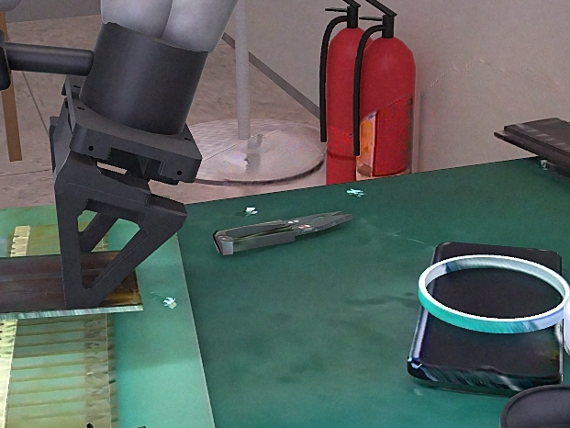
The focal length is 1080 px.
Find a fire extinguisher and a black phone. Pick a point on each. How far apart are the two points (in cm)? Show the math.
Fire extinguisher: at (381, 126), depth ≈ 252.2 cm
Black phone: at (510, 370), depth ≈ 53.1 cm
Gap across the image ≈ 39.4 cm
Depth gap = 252.2 - 53.1 = 199.1 cm
Total distance = sqrt(gap across the image^2 + depth gap^2) = sqrt(39.4^2 + 199.1^2) = 203.0 cm
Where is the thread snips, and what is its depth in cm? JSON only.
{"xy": [316, 222], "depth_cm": 72.0}
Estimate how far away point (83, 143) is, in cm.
51.3
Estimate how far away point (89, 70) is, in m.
0.544
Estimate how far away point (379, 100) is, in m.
2.499
